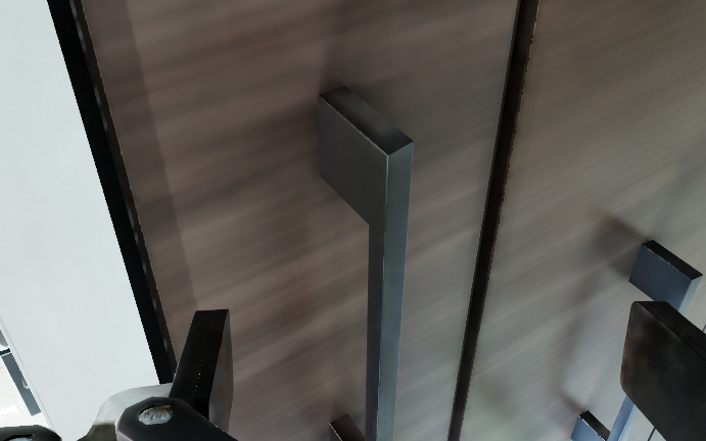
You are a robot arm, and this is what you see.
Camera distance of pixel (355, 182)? ~23.5 cm.
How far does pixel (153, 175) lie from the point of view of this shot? ~21.5 cm.
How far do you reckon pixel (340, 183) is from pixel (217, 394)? ~12.8 cm.
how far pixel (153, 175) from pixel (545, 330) ~29.8 cm.
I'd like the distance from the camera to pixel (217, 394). ~12.5 cm.
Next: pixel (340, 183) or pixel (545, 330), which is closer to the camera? Pixel (340, 183).
